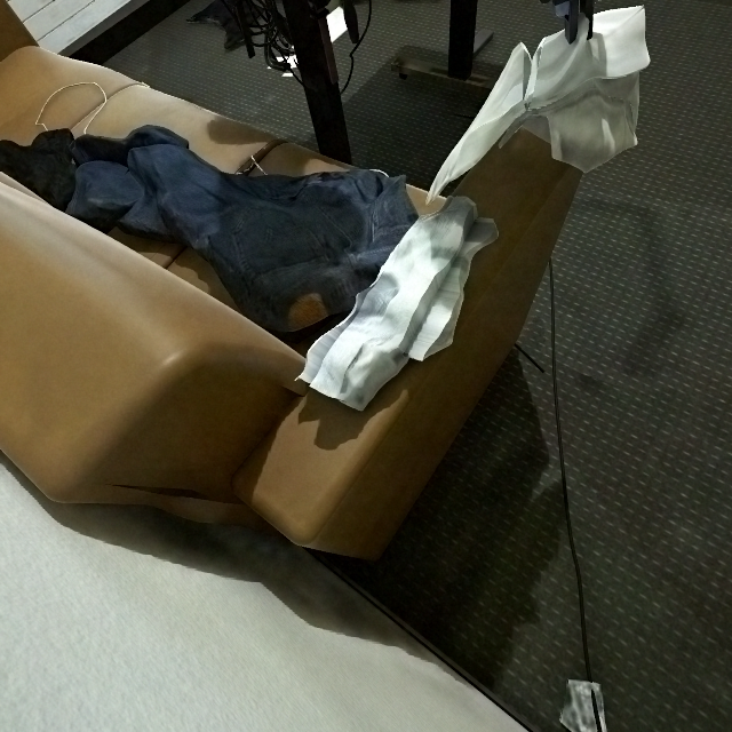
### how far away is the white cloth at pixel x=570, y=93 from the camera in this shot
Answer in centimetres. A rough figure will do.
42 cm.

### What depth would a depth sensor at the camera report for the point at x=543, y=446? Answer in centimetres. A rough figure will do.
107 cm.

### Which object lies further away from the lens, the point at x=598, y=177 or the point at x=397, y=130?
The point at x=397, y=130.

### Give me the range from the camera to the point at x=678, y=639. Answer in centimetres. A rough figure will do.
86 cm.

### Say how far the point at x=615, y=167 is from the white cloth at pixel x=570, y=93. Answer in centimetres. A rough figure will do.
131 cm.

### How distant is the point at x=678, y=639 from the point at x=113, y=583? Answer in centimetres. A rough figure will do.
109 cm.

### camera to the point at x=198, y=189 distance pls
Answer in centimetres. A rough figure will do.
87 cm.

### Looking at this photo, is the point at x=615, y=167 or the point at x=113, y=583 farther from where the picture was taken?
The point at x=615, y=167.

